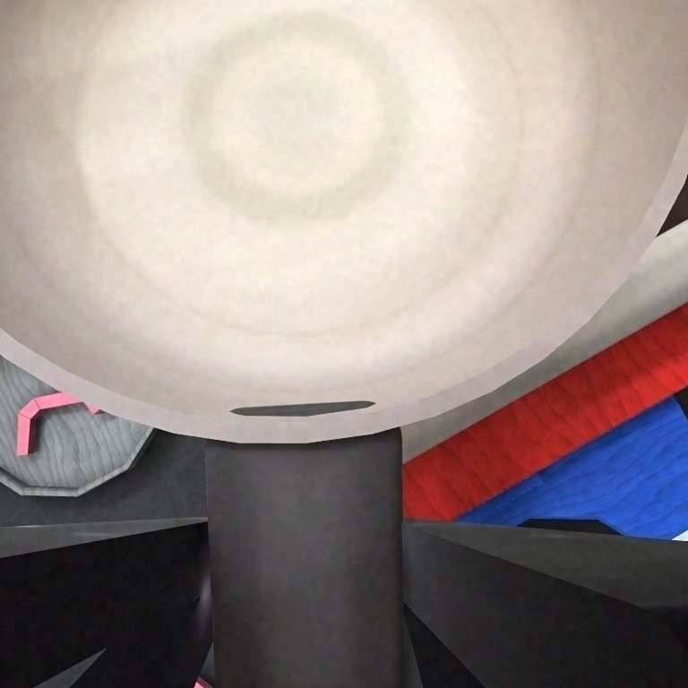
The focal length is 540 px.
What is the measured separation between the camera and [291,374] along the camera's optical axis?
0.296 ft

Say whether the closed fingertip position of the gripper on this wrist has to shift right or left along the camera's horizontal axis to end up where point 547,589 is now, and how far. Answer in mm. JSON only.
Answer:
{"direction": "right", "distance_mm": 16}

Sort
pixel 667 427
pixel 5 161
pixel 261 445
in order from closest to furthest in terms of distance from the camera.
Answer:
pixel 261 445 < pixel 5 161 < pixel 667 427

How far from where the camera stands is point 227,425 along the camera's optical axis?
6.7 cm

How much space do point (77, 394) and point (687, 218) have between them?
150mm

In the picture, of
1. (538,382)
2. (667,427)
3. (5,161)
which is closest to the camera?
(5,161)

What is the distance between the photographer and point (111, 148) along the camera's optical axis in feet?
0.332

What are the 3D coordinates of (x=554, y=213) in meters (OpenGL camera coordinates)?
(0.036, 0.022, -0.093)

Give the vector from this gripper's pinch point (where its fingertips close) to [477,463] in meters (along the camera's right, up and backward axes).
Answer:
(0.046, -0.007, -0.079)

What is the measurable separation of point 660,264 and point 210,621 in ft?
0.438

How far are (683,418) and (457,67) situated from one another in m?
0.144

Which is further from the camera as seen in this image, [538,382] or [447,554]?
[538,382]

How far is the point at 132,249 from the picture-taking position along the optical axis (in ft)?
0.325

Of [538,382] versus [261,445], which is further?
[538,382]

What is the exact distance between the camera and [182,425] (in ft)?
0.219

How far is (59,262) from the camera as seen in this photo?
92mm

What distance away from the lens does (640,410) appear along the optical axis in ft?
0.546

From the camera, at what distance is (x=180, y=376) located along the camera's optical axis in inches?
3.35

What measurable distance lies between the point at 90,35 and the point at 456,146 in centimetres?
7.3

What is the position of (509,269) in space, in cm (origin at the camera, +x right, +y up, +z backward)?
(2.8, 1.3, -9.3)

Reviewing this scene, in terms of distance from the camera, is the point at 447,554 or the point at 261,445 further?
the point at 261,445

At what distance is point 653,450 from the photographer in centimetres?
18.0

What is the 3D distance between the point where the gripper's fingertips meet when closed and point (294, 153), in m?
0.067

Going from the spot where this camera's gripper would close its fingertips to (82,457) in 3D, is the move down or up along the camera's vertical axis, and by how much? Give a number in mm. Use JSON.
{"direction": "down", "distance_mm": 32}

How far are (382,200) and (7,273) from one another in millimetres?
63

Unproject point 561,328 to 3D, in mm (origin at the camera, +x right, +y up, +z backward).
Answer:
(27, 2, -68)

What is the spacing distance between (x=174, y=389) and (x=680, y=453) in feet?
0.573
